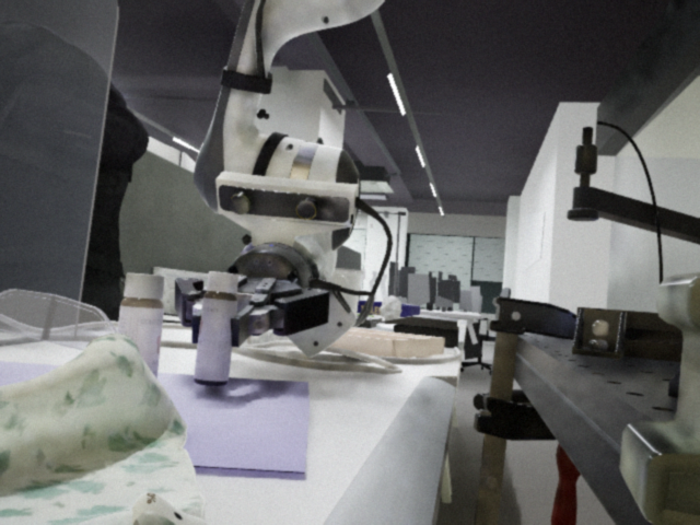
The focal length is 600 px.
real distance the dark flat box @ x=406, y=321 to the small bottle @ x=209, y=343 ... 75.7 cm
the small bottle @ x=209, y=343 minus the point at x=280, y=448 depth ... 12.5 cm
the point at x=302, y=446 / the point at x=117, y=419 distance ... 8.6 cm
